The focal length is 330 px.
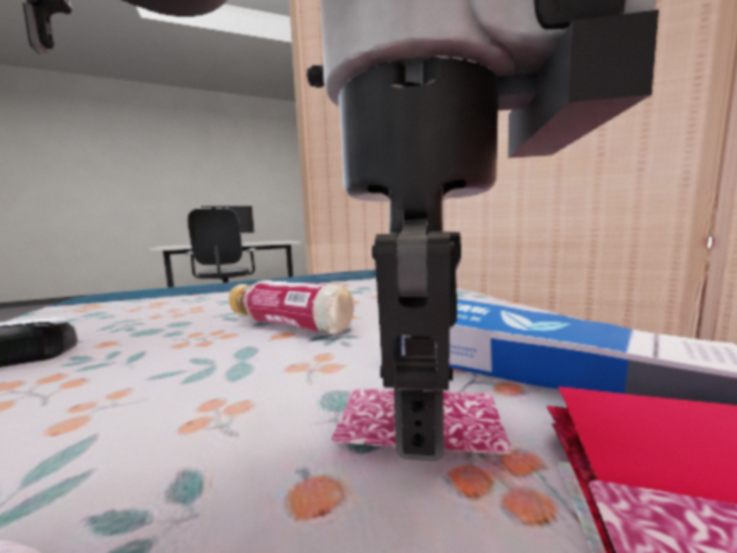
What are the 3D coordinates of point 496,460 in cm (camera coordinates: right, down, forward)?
(6.4, 9.2, 16.1)

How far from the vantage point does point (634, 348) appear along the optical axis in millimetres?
197

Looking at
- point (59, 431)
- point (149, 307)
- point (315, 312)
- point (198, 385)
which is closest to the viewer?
point (59, 431)

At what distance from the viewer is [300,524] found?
5.15 inches

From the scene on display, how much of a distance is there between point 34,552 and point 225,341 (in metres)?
0.274

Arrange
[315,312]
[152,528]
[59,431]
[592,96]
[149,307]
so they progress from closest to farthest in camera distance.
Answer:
[592,96], [152,528], [59,431], [315,312], [149,307]

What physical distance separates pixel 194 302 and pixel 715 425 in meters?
0.643

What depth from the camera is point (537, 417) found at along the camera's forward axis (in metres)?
0.196

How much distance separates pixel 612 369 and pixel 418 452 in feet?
0.472

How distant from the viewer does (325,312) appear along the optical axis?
13.85 inches

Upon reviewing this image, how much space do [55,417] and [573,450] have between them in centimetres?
31.1

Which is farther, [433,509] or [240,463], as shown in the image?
[240,463]

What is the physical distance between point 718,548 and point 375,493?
113 millimetres

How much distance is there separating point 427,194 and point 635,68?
0.077m

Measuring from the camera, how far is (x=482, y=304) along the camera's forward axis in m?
0.285

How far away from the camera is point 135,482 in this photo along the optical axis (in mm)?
158

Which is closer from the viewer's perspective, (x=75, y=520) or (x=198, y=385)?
(x=75, y=520)

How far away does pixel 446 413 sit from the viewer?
18.4 cm

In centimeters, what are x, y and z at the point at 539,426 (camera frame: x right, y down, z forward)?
(9.9, 8.8, 18.6)

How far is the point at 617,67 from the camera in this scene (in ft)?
0.351

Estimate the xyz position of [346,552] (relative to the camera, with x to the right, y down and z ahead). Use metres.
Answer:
(-0.008, 0.101, 0.118)

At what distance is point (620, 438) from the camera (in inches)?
5.57
